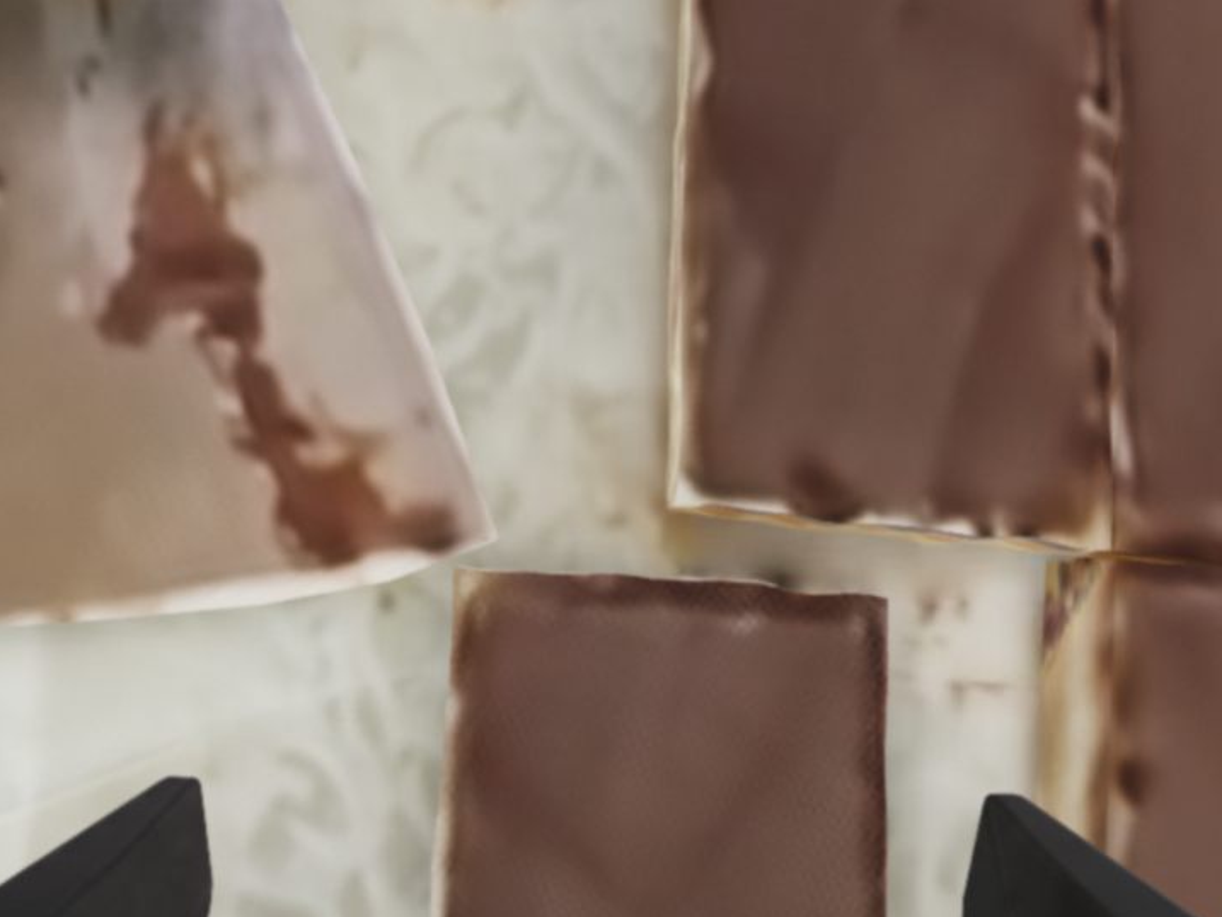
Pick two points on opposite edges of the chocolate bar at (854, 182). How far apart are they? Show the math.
Real size ≈ 5.6 cm
Endpoints: (673, 180), (1112, 186)
Apparent size = √((1112 - 673)² + (186 - 180)²) = 439 px
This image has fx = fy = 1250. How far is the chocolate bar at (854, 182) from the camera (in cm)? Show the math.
Depth = focal length · real size / apparent size = 1250 · 5.6 / 439 = 15.9 cm
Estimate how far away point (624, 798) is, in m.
0.153
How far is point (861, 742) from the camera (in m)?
0.153
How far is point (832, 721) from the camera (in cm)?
15.3
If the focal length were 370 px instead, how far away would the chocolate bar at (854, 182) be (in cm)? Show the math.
Depth = focal length · real size / apparent size = 370 · 5.6 / 439 = 4.7 cm
